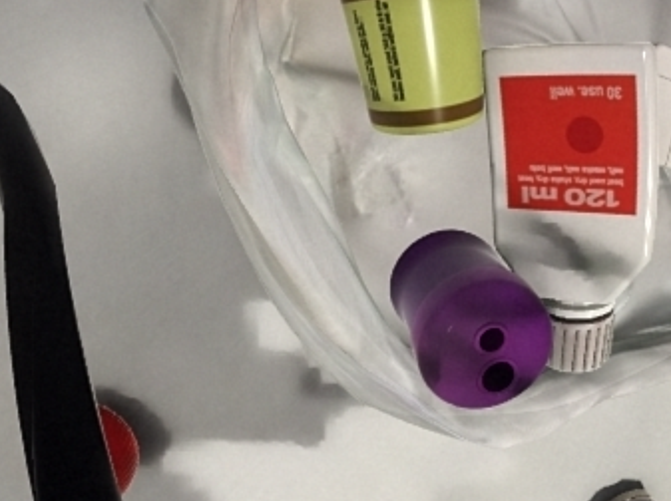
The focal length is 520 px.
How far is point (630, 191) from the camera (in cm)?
13.7
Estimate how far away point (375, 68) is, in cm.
14.5
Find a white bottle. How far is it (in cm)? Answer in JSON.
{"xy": [596, 100], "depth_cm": 13.4}
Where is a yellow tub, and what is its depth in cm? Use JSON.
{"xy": [421, 54], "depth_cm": 13.6}
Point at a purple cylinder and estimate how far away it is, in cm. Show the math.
Position in the image: (423, 259)
Opposite edges: (390, 299), (483, 240)
Size in pixels = sqrt((483 - 390)**2 + (299 - 240)**2) = 110 px
Real size ~ 4.2 cm
Distance = focal length * real size / size in pixels = 520 * 4.2 / 110 = 19.9 cm
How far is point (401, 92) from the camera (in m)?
0.144
